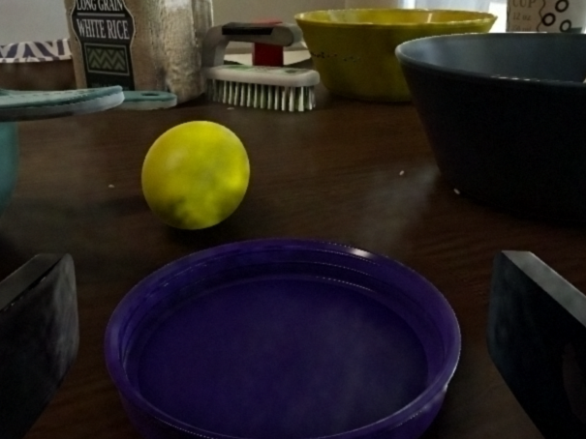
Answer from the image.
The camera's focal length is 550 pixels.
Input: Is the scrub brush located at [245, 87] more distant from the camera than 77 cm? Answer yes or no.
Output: No
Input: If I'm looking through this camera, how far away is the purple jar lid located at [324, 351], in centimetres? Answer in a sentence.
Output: The camera sees the purple jar lid located at [324, 351] at a depth of 15.9 cm.
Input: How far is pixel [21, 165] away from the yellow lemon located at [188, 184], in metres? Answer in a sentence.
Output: In the real scene, pixel [21, 165] and the yellow lemon located at [188, 184] are separated by 0.165 m, point to point.
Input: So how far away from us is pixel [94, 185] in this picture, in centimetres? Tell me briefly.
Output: The distance from the camera to pixel [94, 185] is 29.0 cm.
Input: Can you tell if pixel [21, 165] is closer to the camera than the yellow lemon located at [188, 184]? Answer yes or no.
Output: No
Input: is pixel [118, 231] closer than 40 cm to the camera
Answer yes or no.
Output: Yes
